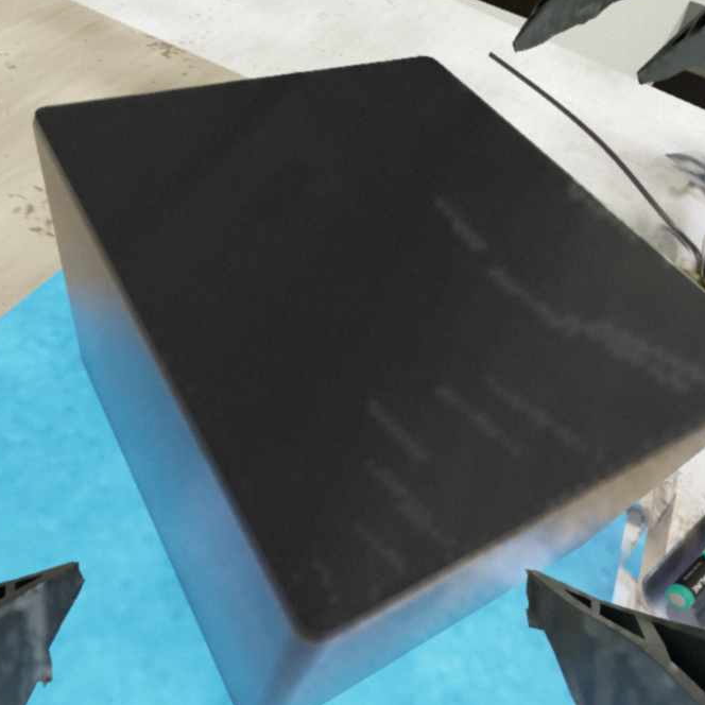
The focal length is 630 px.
nearest to cam (the large black box at (x=276, y=261)|point (x=544, y=229))	The large black box at (x=276, y=261).
nearest to cam (point (x=229, y=286)|point (x=431, y=157))	Point (x=229, y=286).
nearest to cam (point (x=418, y=364)|point (x=458, y=681))	Point (x=418, y=364).
nearest to cam (point (x=397, y=158)|point (x=489, y=328))	Point (x=489, y=328).
